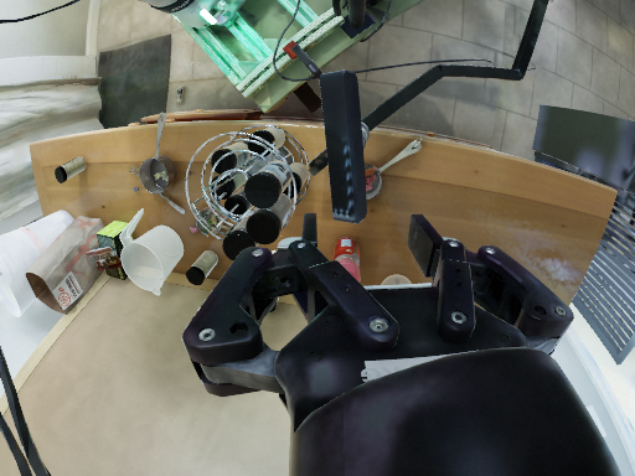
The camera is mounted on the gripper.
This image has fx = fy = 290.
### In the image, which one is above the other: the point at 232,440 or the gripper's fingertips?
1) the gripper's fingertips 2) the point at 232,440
1

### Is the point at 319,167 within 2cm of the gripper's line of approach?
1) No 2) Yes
1

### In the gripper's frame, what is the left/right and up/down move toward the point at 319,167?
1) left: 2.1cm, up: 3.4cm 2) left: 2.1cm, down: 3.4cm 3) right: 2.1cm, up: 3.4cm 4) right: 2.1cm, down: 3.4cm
2

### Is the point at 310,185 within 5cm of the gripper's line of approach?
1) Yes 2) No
2

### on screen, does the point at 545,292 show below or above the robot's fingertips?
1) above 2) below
2

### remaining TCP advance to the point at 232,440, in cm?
1.8cm

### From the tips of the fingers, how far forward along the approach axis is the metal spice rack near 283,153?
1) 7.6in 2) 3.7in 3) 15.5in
3

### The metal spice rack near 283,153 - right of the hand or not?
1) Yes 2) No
2

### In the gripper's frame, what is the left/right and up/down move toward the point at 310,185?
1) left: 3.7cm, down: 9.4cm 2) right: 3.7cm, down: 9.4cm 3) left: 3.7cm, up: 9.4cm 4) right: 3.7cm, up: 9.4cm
1

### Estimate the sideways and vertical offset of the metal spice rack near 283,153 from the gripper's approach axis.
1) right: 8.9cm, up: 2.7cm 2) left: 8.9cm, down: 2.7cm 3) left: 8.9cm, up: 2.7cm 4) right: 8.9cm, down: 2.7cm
2

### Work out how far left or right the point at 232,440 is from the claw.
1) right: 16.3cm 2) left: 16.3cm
2

